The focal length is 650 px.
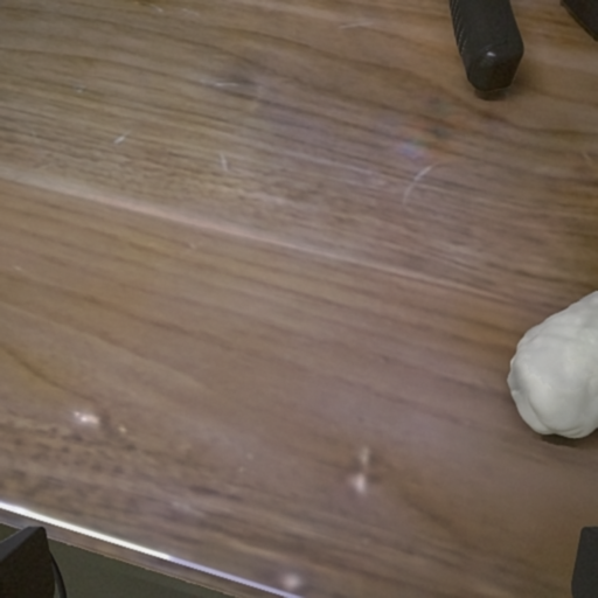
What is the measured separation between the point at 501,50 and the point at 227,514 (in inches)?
7.14

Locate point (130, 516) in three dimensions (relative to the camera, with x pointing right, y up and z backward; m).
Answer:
(-0.048, -0.063, -0.186)

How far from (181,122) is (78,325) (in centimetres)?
8.7

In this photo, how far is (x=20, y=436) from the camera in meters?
0.196

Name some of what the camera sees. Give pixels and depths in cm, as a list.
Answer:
- black grip strengthener [479, 33]: 23.4 cm

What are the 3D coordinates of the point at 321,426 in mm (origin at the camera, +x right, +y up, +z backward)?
(7, -39, -196)

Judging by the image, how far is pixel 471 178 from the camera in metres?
0.233

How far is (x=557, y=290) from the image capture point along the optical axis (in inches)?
8.43

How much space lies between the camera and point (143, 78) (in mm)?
255

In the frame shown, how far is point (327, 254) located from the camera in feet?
0.725

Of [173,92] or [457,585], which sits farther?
[173,92]

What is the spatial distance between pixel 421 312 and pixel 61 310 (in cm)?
11.8

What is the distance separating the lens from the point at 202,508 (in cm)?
18.7

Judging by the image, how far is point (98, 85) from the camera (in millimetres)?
253

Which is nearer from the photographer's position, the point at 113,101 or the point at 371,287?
the point at 371,287

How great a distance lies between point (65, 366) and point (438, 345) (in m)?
0.118

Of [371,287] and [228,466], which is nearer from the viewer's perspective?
[228,466]

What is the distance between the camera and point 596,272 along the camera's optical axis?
8.53 inches
